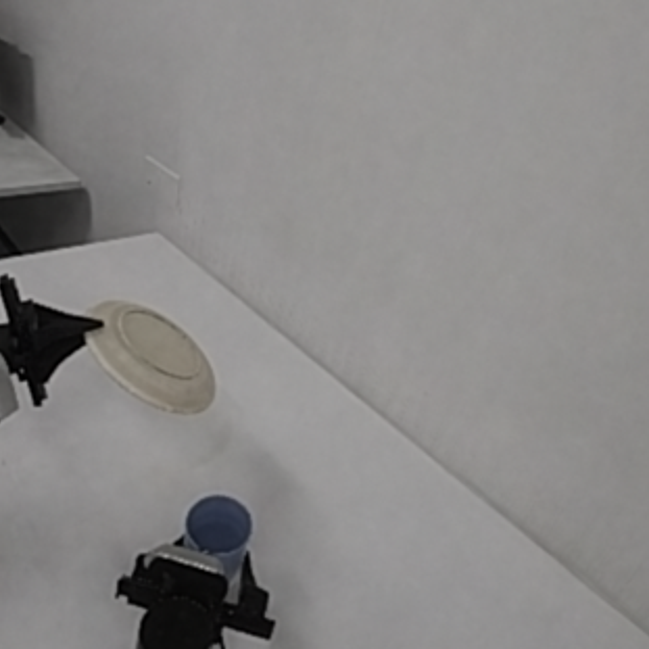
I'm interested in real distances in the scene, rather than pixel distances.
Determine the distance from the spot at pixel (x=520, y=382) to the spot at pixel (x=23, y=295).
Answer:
approx 38.3 inches
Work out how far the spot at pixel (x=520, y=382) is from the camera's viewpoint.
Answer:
Roughly 33.3 inches from the viewpoint.
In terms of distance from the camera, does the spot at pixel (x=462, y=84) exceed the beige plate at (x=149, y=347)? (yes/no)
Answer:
yes
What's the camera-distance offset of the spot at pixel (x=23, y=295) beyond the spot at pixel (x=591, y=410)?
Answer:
My estimate is 13.3 inches.
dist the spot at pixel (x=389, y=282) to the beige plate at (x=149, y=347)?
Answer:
Around 17.8 inches.
